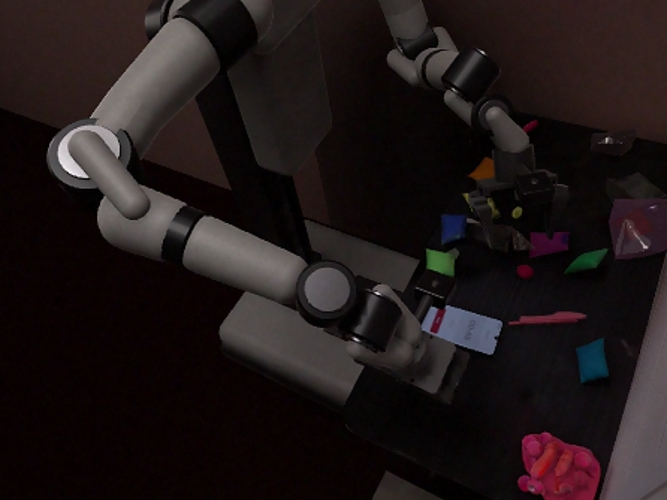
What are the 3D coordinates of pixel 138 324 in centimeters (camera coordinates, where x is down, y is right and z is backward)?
(24.5, -64.6, -188.4)

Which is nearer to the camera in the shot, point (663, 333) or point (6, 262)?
point (663, 333)

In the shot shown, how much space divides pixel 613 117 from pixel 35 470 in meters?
1.742

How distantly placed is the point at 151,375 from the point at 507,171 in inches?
52.78

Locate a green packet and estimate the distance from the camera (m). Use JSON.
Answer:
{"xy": [592, 258], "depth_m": 0.940}

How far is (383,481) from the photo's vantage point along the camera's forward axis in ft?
4.500

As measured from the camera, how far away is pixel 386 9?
3.258 ft

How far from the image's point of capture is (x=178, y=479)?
155.8 cm

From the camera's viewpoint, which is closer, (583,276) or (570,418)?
(570,418)

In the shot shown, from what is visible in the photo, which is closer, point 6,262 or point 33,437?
point 33,437

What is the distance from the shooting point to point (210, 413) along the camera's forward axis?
166.2cm

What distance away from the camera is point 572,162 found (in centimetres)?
114.5

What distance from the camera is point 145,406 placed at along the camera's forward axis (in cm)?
170.2

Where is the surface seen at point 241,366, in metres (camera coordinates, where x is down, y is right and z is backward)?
(0.354, -0.281, -1.742)

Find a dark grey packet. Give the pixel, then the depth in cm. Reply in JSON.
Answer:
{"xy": [633, 189], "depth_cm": 107.1}

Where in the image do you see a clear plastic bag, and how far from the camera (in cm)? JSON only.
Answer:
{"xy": [606, 142], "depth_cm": 112.8}

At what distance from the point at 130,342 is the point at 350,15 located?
3.978 feet

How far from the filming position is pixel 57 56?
209.3cm

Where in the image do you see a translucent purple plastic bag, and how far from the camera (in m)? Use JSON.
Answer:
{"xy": [643, 219], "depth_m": 0.987}

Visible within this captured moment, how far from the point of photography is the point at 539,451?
795 millimetres

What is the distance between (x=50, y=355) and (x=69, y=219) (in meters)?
0.602
